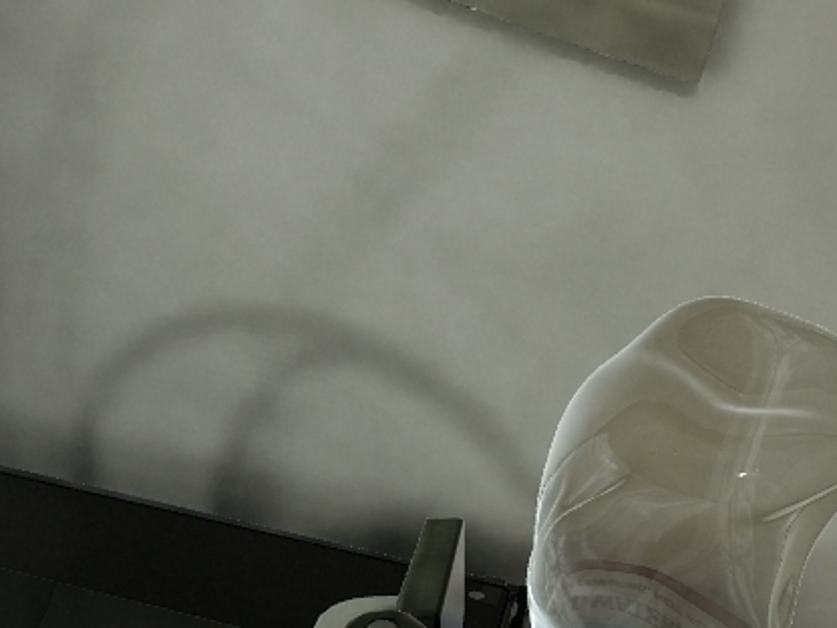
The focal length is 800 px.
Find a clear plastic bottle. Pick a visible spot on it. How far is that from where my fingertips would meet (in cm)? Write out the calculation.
Where the fingertips would meet: at (672, 544), depth ≈ 16.6 cm
Clear plastic bottle: at (652, 447), depth ≈ 14.2 cm
Ahead = object depth - fingertip depth = 14.2 - 16.6 = -2.4 cm
Right of the fingertips ≈ -0.8 cm
Down from the fingertips ≈ -2.2 cm
Straight-line distance = sqrt(ahead^2 + right^2 + down^2) = sqrt((-2.4)^2 + (-0.8)^2 + (-2.2)^2) = 3.4 cm
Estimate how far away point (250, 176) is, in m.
0.190
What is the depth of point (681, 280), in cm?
18.2
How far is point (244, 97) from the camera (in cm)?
18.0
